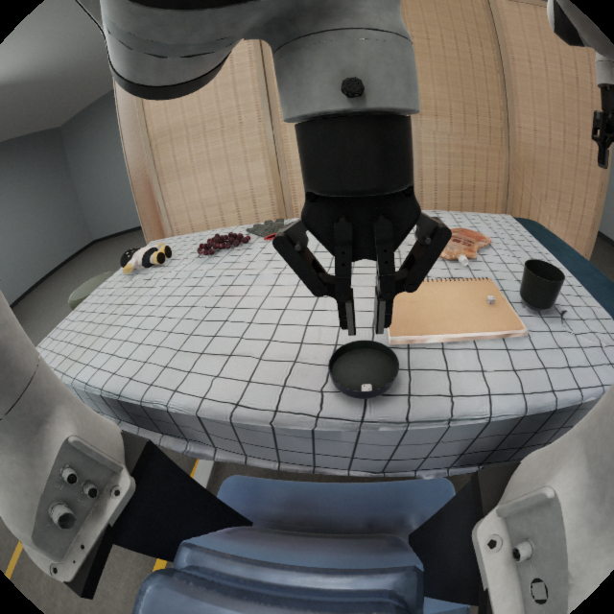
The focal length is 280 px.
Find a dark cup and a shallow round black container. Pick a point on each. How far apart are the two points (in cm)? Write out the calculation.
Dark cup: pixel (540, 280), depth ~ 31.0 cm
Shallow round black container: pixel (349, 372), depth ~ 31.5 cm
Offset in the image plane ~ 31.9 cm
Depth offset = 31.5 - 31.0 = 0.5 cm
Total distance = sqrt(offset in the image plane**2 + depth offset**2) = sqrt(31.9**2 + 0.5**2) = 31.9 cm
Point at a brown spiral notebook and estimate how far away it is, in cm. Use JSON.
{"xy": [461, 300], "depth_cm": 38.6}
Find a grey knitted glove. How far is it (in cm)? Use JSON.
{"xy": [260, 230], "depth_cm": 77.2}
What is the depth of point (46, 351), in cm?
44.1
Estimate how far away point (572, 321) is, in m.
0.308
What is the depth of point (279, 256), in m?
0.627
